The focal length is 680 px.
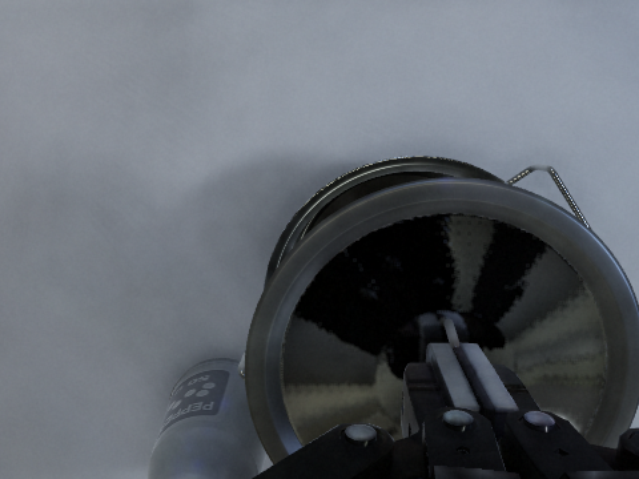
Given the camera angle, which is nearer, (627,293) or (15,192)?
(627,293)

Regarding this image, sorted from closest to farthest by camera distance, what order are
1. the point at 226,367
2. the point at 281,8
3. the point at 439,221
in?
the point at 439,221, the point at 281,8, the point at 226,367

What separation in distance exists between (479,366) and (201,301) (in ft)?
0.472

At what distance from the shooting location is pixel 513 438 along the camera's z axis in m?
0.119

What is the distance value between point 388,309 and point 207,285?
11.5 cm

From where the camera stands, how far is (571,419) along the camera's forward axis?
0.177 m

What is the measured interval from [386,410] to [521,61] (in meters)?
0.141

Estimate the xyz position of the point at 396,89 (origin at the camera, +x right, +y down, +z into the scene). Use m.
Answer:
(0.028, -0.054, 0.248)

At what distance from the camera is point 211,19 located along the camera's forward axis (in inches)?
9.53

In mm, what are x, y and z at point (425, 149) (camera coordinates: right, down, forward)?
(39, -33, 253)

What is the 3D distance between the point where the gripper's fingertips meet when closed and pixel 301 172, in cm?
11.2

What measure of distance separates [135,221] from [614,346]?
172 mm

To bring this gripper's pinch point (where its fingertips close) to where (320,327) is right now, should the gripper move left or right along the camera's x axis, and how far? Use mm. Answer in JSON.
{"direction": "left", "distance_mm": 31}

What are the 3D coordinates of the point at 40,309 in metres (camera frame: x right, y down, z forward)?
(-0.110, 0.028, 0.268)

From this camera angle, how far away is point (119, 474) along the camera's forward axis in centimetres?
28.5

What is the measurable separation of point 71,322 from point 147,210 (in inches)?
2.21

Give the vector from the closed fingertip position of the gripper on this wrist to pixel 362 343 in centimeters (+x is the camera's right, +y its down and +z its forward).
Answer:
(-2.1, -0.8, 0.2)

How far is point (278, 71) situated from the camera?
246mm

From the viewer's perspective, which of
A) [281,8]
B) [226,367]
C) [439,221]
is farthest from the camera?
[226,367]

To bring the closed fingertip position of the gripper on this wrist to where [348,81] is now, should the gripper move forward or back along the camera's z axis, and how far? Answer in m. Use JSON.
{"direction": "forward", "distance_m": 0.079}

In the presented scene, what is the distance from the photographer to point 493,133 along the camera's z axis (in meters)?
0.251

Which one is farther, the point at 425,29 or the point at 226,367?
the point at 226,367

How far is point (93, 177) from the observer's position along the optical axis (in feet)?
0.838

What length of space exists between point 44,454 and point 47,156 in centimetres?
12.5

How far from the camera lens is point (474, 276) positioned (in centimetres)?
16.7

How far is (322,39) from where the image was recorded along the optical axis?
9.59 inches
